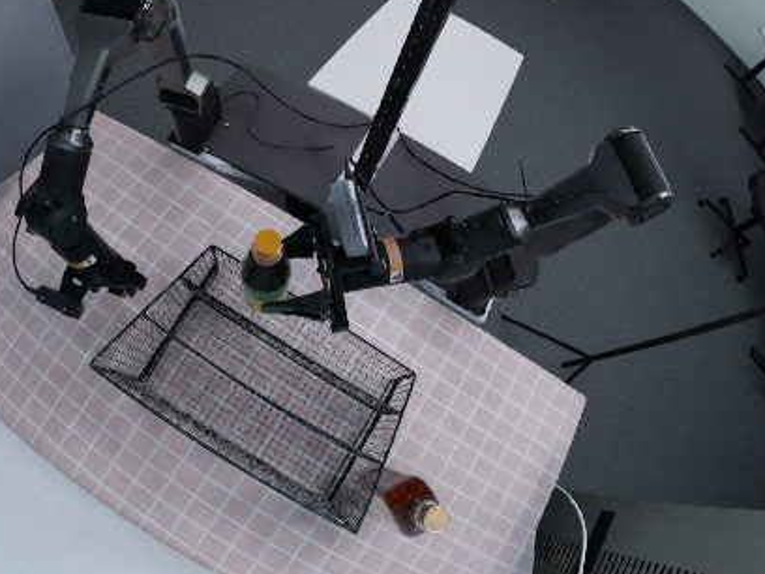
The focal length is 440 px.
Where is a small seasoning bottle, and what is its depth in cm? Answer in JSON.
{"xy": [263, 259], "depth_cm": 40.9}
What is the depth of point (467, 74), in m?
0.940
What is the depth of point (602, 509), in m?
0.701
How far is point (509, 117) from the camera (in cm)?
193.4
